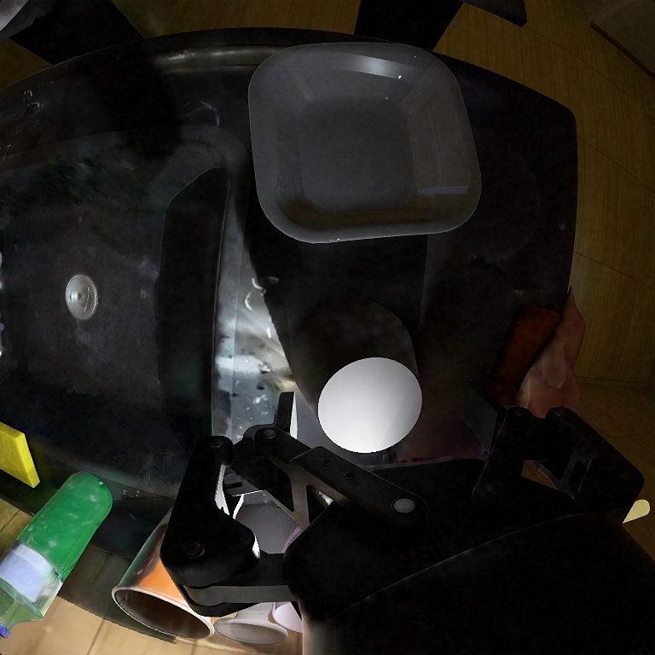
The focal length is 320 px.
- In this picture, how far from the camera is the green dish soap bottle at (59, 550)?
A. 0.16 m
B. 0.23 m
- A
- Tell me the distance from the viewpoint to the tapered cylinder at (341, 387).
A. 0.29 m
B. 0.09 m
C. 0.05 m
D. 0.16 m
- D
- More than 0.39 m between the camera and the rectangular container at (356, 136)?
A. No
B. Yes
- A
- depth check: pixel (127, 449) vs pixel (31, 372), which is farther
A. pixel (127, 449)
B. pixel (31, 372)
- B
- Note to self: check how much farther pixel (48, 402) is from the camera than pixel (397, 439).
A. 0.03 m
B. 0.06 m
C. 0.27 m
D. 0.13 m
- D
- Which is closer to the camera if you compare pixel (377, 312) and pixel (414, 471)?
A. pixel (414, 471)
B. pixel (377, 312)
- A
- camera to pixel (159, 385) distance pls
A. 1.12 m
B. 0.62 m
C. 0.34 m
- C
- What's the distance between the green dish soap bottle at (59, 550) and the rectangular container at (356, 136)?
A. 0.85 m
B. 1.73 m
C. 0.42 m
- C
